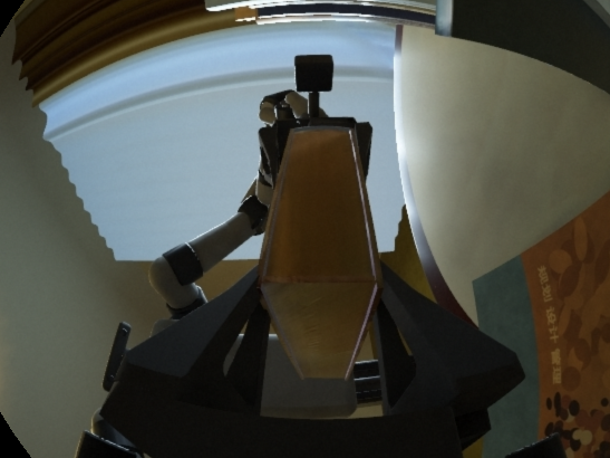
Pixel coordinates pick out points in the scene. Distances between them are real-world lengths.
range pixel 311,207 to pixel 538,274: 138 mm
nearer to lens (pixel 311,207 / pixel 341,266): pixel 341,266
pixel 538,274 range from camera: 104 mm
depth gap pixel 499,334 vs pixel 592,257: 72 mm
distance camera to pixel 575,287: 74 mm
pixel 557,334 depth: 82 mm
